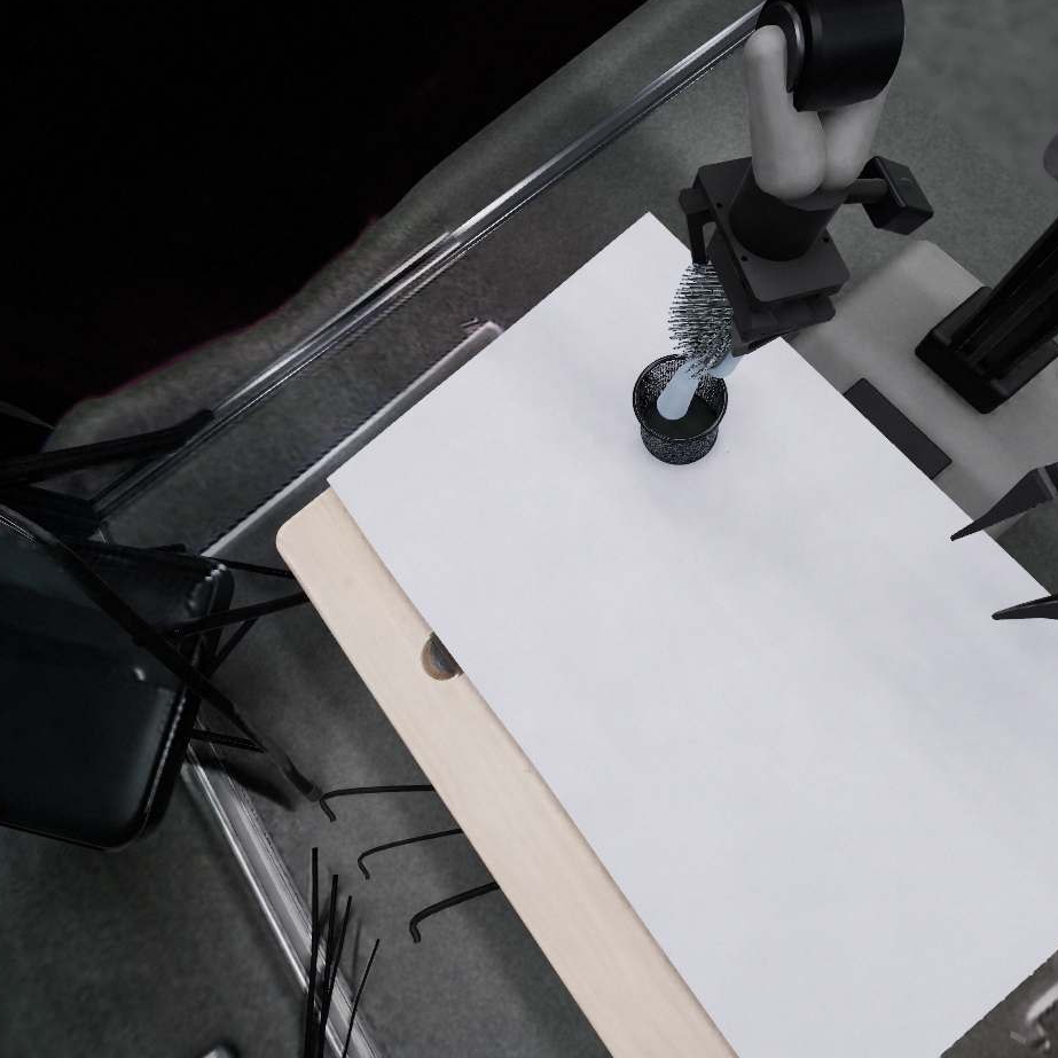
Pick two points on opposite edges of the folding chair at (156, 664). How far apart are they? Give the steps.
Physical span ≈ 41.3 cm
Edge pixels: (156, 547), (156, 834)
Span in pixels = 834 − 547 = 287 px
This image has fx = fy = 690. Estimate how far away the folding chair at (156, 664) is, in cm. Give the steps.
Distance = focal length × physical span / span in pixels = 690 × 41.3 / 287 = 99.3 cm
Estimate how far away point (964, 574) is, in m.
0.678
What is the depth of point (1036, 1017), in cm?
109.5
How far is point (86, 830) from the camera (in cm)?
95.1
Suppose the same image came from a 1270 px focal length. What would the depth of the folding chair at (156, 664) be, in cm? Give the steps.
Distance = focal length × physical span / span in pixels = 1270 × 41.3 / 287 = 182.8 cm
